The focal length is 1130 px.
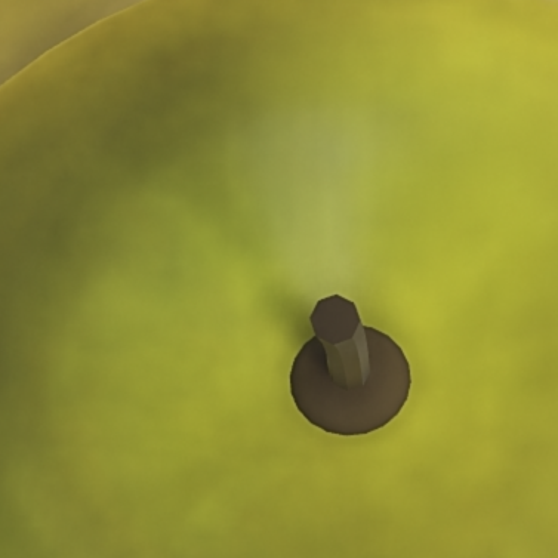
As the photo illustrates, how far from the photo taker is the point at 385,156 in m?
0.06

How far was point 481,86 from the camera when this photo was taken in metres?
0.06

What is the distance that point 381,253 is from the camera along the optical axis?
5.7cm

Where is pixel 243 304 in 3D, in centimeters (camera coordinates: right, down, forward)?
(-0.2, 0.1, 5.6)

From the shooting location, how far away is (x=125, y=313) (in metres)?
0.05

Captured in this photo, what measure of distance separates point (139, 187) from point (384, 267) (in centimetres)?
1.3

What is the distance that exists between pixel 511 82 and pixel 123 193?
19 millimetres

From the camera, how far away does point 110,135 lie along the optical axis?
0.06 meters

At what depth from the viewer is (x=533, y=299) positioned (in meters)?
0.05

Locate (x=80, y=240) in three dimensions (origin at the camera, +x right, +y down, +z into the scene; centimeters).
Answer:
(-0.9, -0.2, 5.4)

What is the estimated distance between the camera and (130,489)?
48 millimetres

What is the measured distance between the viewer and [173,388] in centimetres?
5.3

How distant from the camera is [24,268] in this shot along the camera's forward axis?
0.173ft

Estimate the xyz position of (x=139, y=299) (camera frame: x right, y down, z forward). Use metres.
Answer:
(-0.007, 0.001, 0.054)

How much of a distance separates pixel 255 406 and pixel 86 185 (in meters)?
0.01
